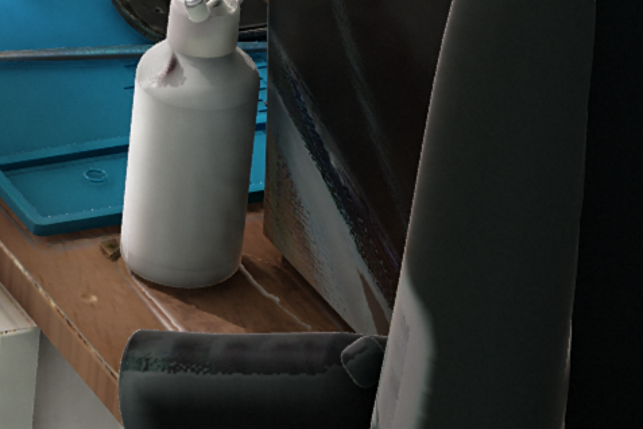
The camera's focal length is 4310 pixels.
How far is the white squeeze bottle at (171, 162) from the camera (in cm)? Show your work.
Physical size ~ 4.3 cm
Opposite edges: (128, 158), (250, 171)
Size in pixels = sqrt((250 - 128)**2 + (171 - 158)**2) = 123 px
Depth = focal length * physical size / size in pixels = 4310 * 4.3 / 123 = 150.7 cm
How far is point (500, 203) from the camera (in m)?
1.29
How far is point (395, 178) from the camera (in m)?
1.42
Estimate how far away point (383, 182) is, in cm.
143.1
